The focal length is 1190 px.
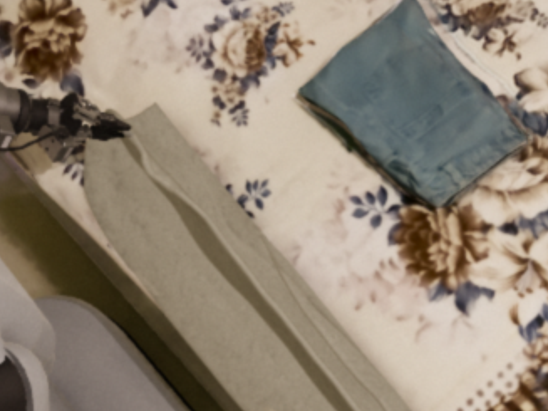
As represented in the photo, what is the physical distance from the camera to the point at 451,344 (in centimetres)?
183.5

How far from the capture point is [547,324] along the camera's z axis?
1.819m

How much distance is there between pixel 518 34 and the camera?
6.538 feet

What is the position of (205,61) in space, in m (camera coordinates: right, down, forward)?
(-0.120, -0.252, 2.072)

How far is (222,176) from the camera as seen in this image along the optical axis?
201.7 cm

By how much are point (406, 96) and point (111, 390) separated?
760 mm

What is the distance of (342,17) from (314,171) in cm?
28.9

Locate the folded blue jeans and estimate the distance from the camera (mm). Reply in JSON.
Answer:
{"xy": [376, 81], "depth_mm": 1973}

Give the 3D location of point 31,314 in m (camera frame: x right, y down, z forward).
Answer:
(-0.292, 0.131, 1.428)

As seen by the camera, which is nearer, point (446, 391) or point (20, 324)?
point (20, 324)

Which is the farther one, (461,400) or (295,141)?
(295,141)

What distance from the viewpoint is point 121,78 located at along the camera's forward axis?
6.914 ft

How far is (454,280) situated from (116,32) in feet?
2.472

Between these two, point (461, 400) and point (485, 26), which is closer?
point (461, 400)

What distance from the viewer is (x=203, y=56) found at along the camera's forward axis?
2.075m

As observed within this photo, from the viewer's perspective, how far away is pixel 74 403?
217.3 cm

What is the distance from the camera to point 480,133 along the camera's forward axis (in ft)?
6.278

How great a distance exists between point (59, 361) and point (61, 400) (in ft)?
0.341
